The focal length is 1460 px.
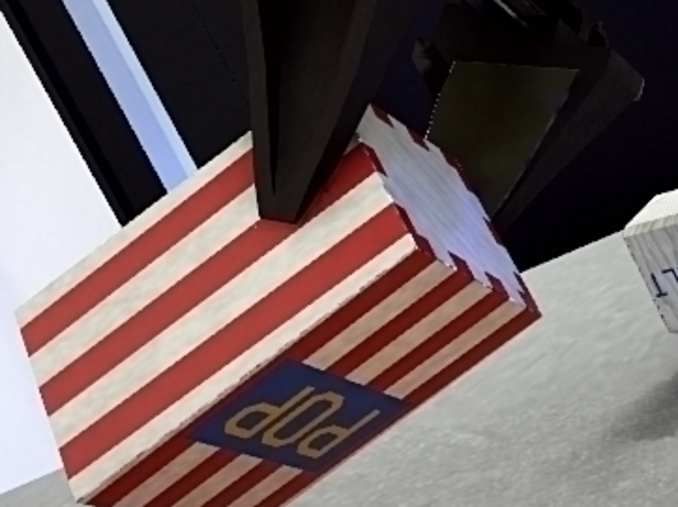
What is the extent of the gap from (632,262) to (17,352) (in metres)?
0.71

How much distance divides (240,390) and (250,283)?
0.02m

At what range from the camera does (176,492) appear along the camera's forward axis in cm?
34.9

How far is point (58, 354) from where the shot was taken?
34.8cm

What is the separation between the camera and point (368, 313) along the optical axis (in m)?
0.32

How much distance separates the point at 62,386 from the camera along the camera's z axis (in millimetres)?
345

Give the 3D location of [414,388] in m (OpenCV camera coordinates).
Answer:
(0.018, 0.033, 0.356)

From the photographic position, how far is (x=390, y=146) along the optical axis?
1.098ft

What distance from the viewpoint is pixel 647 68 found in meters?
1.73

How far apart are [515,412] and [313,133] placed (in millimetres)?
371

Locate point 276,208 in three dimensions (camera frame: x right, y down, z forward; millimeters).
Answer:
(-14, -10, 322)

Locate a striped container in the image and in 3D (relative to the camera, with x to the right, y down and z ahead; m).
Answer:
[319, 339], at (-0.004, 0.019, 0.318)

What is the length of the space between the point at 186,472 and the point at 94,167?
4.721ft

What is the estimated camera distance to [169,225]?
1.119 feet

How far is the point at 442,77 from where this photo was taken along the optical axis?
40.0 cm
